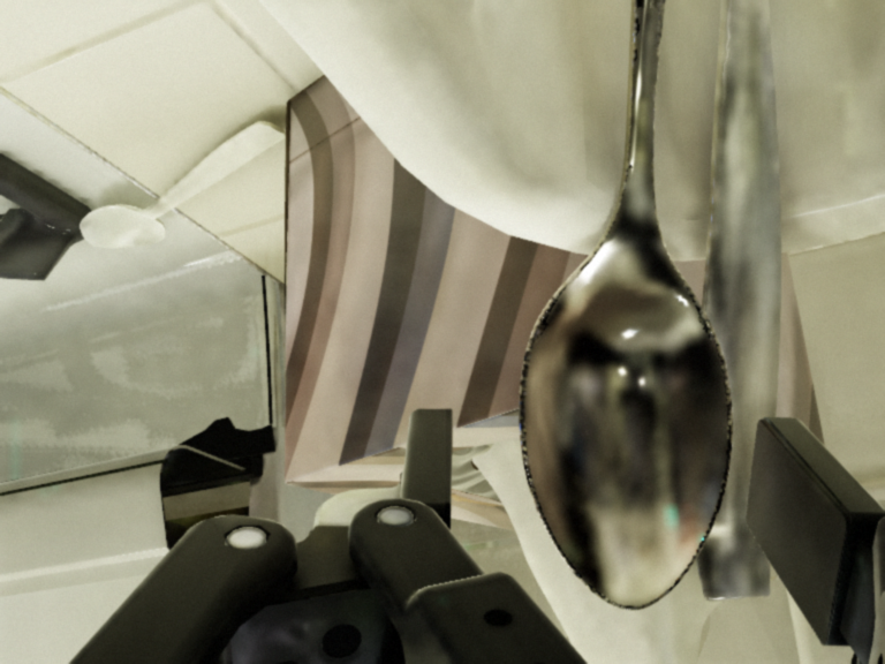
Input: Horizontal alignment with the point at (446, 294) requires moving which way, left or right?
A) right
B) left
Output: B
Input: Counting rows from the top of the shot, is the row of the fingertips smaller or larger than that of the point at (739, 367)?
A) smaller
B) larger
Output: B
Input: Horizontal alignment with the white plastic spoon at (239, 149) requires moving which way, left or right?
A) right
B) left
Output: B
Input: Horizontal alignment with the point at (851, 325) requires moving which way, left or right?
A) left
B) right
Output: B
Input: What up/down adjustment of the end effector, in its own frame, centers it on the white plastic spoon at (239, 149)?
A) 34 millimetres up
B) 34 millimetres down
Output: A
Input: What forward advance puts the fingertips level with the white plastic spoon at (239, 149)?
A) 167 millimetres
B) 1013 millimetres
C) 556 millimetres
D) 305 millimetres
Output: A
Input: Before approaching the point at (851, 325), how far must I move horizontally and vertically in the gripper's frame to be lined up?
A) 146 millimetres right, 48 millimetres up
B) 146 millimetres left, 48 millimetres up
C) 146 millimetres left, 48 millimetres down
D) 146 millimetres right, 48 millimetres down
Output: D
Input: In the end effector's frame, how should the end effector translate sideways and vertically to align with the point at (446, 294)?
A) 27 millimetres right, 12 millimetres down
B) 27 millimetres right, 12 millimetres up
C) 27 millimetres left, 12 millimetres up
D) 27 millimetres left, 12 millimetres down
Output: C
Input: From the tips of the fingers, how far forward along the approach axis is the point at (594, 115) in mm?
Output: 12 millimetres
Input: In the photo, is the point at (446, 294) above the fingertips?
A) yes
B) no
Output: A
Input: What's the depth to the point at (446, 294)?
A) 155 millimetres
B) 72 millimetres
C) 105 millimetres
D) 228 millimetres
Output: D
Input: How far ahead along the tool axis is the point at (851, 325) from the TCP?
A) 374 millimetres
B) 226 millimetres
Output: B
